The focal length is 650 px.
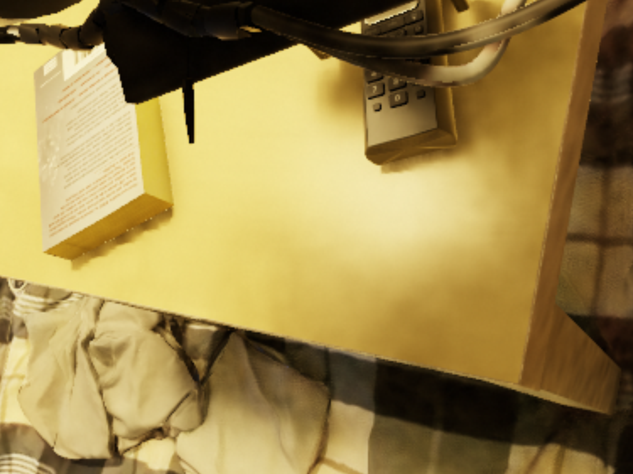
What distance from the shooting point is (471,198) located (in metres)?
0.357

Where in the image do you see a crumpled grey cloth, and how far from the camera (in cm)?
(144, 382), 87.7 cm

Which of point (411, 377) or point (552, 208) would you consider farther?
point (411, 377)

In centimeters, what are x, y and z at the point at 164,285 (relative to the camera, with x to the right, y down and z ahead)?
(-10.6, 3.4, 44.9)

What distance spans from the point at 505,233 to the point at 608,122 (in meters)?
0.491

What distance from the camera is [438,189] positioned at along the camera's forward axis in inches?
14.49

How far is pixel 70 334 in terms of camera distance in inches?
40.17

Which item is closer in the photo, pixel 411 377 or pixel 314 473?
pixel 411 377

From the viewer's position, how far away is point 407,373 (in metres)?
0.727

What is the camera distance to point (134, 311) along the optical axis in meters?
0.913

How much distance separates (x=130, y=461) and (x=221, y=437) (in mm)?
178

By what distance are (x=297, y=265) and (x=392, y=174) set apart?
0.079 m

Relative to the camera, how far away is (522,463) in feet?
2.233

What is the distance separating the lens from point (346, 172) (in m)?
0.400

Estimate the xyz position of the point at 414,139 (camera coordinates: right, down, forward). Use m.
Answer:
(0.053, -0.053, 0.361)

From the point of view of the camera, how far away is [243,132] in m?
0.450

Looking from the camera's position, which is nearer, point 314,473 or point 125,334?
point 314,473

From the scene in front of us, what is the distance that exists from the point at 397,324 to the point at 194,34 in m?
0.200
